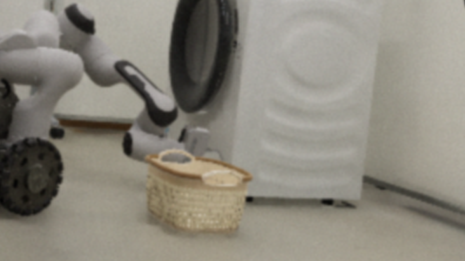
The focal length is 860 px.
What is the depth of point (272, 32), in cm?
264.3
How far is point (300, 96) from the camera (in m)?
2.70
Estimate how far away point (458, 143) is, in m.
2.62
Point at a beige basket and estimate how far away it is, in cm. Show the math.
Location: (169, 187)
Opposite edges: (146, 181), (243, 208)
Span in pixels = sqrt((243 - 146)^2 + (208 - 181)^2) = 101 px
Physical span ≈ 27.3 cm
Distance from the camera = focal length * physical span / span in pixels = 860 * 27.3 / 101 = 232.5 cm
